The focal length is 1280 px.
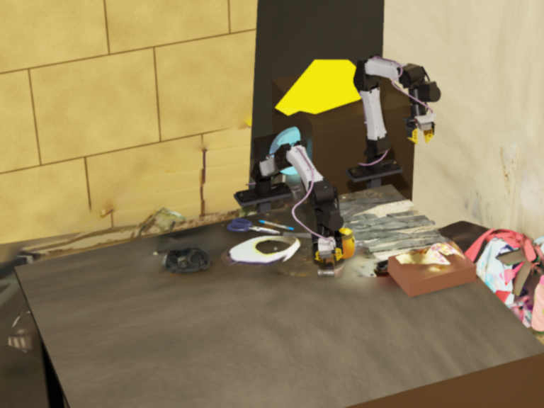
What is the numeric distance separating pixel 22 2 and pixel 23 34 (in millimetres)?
119

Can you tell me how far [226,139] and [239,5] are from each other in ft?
1.83

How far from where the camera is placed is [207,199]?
203.40 inches

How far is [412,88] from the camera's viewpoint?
460.5 cm

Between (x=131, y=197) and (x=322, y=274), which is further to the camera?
(x=131, y=197)

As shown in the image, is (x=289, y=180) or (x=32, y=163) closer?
(x=32, y=163)

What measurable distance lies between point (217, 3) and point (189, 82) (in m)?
0.33

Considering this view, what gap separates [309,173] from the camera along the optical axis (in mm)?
4341

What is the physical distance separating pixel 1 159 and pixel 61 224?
1.260ft

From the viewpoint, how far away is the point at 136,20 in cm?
467.0

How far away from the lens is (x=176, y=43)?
15.671 ft

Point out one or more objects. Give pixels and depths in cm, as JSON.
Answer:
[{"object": "speckled slab", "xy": [406, 204], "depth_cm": 476.4}, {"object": "scissors", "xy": [243, 226], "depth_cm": 464.6}, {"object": "yellow polygon", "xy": [321, 88], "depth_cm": 510.3}, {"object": "brown handled hammer", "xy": [336, 273], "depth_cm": 436.9}]

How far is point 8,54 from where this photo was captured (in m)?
4.55

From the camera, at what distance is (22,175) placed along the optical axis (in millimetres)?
4803

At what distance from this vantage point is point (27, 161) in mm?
4785

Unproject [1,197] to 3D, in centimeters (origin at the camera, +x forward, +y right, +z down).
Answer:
(481.6, -101.9, -2.3)

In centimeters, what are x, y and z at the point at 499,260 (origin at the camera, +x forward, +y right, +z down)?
(461.0, 82.0, 20.3)

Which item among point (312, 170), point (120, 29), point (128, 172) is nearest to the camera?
point (312, 170)
